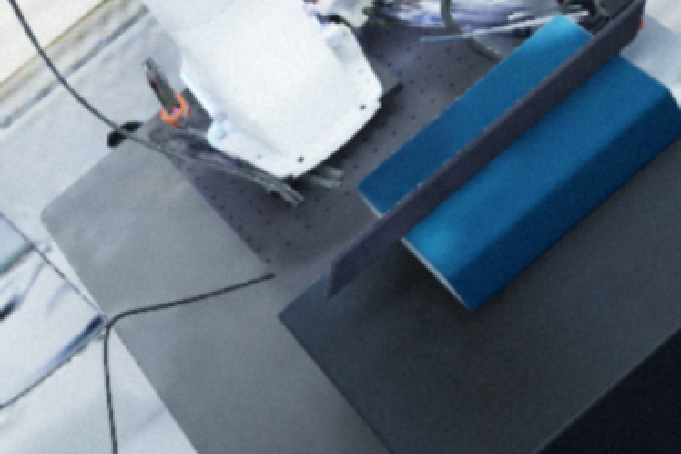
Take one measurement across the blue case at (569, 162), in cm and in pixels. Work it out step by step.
Actual size ≈ 23.3 cm
Opposite edges: (436, 276), (663, 83)
Apparent size = √((663 - 436)² + (276 - 83)²) = 298 px
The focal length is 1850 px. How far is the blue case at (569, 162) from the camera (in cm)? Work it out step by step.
Distance from the camera = focal length × actual size / apparent size = 1850 × 23.3 / 298 = 144.6 cm
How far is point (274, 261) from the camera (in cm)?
180.1
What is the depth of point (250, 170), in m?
1.86
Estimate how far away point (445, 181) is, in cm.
147.3
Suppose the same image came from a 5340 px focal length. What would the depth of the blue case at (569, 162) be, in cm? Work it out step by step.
Distance from the camera = focal length × actual size / apparent size = 5340 × 23.3 / 298 = 417.5 cm
